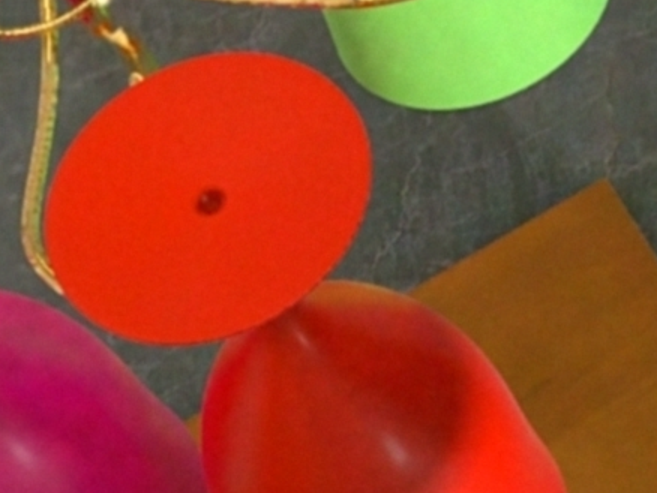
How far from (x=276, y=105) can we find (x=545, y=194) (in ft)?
1.29

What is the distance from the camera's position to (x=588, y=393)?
1071mm

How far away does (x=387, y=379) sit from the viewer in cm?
80.0

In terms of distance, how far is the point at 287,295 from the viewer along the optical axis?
2.389 feet

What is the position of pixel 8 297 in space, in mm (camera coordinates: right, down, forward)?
(-81, 13, 861)

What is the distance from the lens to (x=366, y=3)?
0.77 metres

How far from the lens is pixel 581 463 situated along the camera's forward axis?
3.475 ft

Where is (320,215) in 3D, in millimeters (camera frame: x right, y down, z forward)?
(-2, -7, 738)

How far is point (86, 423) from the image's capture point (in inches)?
33.53

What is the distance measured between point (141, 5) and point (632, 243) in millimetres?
239

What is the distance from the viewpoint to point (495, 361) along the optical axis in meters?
1.09

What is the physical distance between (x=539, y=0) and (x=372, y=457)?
182 mm

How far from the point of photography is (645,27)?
3.817ft

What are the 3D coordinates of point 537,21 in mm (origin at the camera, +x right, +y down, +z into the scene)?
(57, -61, 936)

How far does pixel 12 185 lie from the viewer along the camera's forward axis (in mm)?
1221

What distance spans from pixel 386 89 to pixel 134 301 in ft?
0.76
